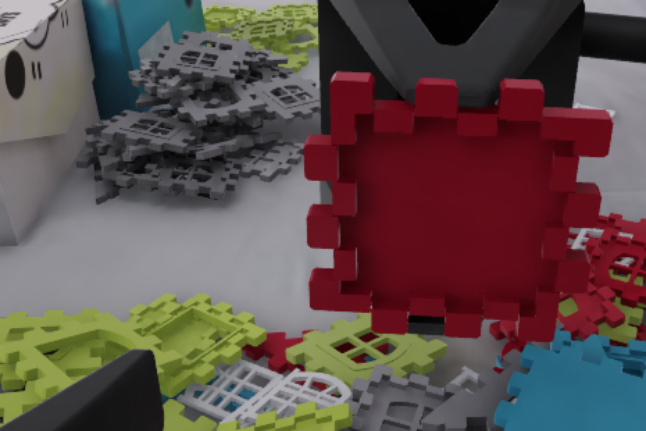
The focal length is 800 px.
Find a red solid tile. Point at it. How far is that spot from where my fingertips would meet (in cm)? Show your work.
Where the fingertips would meet: at (421, 394), depth ≈ 11.2 cm
Red solid tile: at (509, 177), depth ≈ 14.3 cm
Ahead = object depth - fingertip depth = 14.3 - 11.2 = 3.1 cm
Right of the fingertips ≈ 1.6 cm
Down from the fingertips ≈ -3.0 cm
Total distance = √(ahead² + right² + down²) = √(3.1² + 1.6² + (-3.0)²) = 4.6 cm
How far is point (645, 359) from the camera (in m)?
0.296
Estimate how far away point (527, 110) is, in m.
0.134
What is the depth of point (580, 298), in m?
0.359
